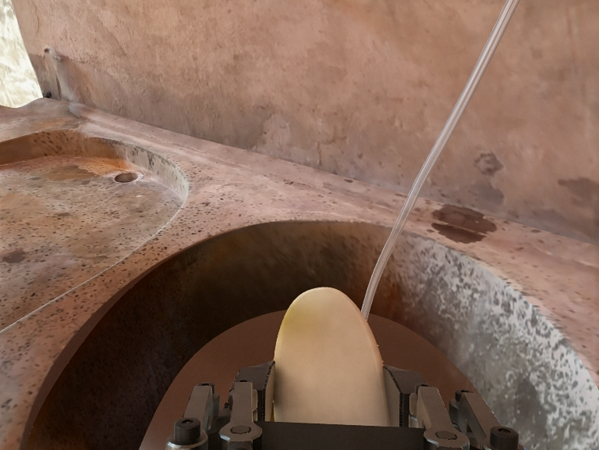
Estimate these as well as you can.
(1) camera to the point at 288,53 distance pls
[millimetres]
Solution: roughly 573 millimetres
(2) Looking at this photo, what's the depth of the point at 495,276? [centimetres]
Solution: roughly 45.4 centimetres
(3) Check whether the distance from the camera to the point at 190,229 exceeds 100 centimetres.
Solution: no
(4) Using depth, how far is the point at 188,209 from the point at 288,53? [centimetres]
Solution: roughly 23.6 centimetres
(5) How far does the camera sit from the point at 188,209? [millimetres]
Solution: roughly 575 millimetres
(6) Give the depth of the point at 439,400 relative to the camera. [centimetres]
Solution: roughly 13.7 centimetres
